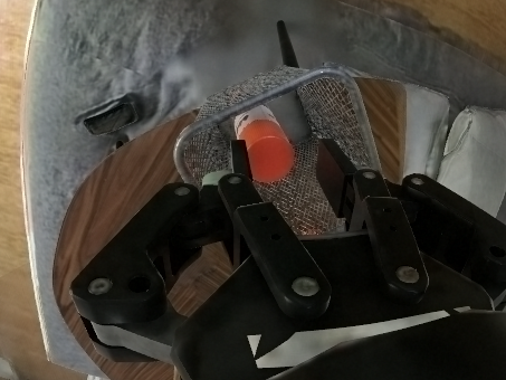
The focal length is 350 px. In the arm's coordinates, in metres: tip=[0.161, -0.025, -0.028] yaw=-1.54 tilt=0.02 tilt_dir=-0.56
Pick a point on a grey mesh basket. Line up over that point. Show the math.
Grey mesh basket: at (290, 117)
Going straight down, the gripper lands at: (279, 151)
Gap right in the image ~ 0.029 m
Gap up in the image ~ -0.019 m (as if seen from straight overhead; perspective puts the point's pixel above the landing spot)
Image right, in the arm's axes = (cos(yaw), sin(yaw)) = (cos(-1.54), sin(-1.54)) = (0.031, -1.000)
Image up, in the arm's axes = (-sin(yaw), cos(yaw)) = (1.000, 0.031)
Move = gap right * image right + gap up * image up = 0.029 * (0.031, -1.000) + (-0.019) * (1.000, 0.031) = (-0.018, -0.030) m
Target = tip + move = (0.161, -0.025) + (-0.018, -0.030) = (0.143, -0.055) m
Distance to move = sqrt((-0.018)**2 + (-0.030)**2) = 0.035 m
Lined up to begin with (within 0.02 m)? 0.035 >= 0.02, so no
